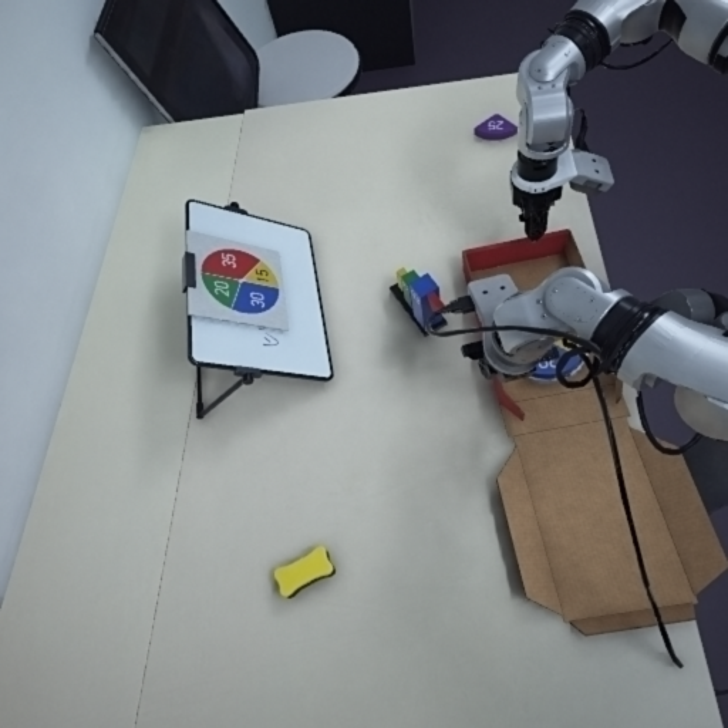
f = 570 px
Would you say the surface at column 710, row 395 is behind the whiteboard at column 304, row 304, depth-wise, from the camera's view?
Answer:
Nope.
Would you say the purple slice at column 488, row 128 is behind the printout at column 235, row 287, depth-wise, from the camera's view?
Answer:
Yep.
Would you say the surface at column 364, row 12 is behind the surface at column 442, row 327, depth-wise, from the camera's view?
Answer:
Yep.
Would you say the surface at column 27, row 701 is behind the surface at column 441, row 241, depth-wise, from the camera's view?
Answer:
Nope.
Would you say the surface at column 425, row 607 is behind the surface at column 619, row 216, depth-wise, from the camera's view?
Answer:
Nope.
